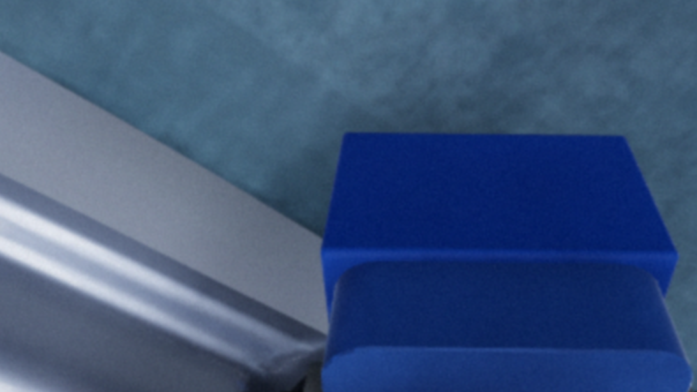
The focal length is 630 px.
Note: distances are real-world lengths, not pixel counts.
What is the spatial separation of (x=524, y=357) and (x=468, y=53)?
13.2cm

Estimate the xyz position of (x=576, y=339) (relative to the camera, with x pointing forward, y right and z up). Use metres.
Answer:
(0.096, 0.036, -0.022)

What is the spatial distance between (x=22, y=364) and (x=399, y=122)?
0.215 m

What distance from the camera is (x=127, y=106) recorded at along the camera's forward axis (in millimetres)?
232

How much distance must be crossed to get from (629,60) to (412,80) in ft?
0.244

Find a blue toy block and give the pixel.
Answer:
(447, 355)

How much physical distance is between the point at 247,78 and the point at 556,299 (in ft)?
0.486

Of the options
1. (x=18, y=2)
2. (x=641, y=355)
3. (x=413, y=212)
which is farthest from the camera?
(x=18, y=2)

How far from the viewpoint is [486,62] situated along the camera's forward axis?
207mm

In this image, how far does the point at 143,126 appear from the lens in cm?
23.6

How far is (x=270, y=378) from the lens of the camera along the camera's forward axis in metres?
0.389

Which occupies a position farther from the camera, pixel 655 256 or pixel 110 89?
pixel 110 89

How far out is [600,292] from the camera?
0.103 metres

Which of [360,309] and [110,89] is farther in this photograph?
[110,89]

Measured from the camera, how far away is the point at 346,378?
0.339 ft

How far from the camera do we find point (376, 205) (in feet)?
0.397

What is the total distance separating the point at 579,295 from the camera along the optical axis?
103mm

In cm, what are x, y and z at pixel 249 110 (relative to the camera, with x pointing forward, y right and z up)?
(22.8, -3.5, 3.1)
